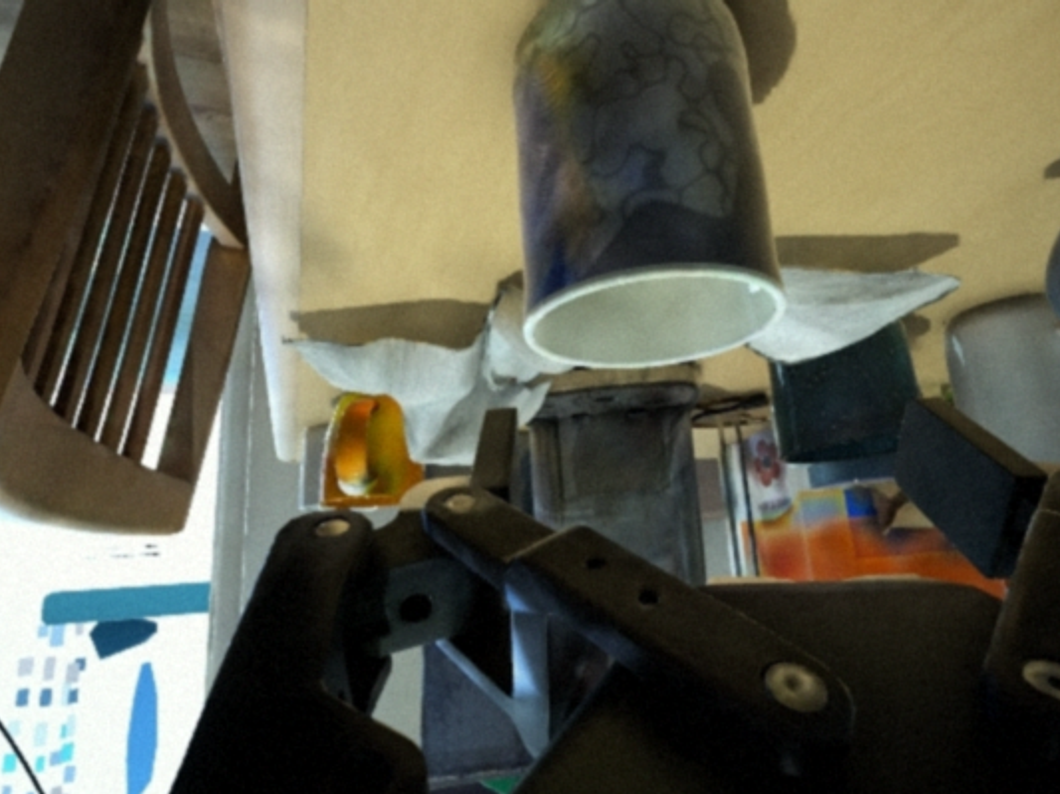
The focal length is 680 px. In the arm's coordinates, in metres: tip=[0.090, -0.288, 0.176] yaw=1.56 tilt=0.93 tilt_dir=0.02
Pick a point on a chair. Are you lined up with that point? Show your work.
Chair: at (6, 275)
Spot straight below the gripper: (646, 9)
Offset right in the image ~ -0.263 m
Offset up in the image ~ -0.110 m
Image right, in the arm's axes = (cos(yaw), sin(yaw)) = (cos(1.56), sin(1.56)) = (0.011, 1.000)
Image up, in the arm's axes = (-sin(yaw), cos(yaw)) = (-1.000, 0.011)
Move = offset right * image right + offset up * image up = -0.263 * (0.011, 1.000) + (-0.110) * (-1.000, 0.011) = (0.107, -0.264) m
Goal = tip + move = (0.090, -0.288) + (0.107, -0.264) = (0.197, -0.552) m
Length of the move = sqrt(0.107**2 + (-0.264)**2) = 0.285 m
Lined up (within 0.02 m)? 0.285 >= 0.02, so no
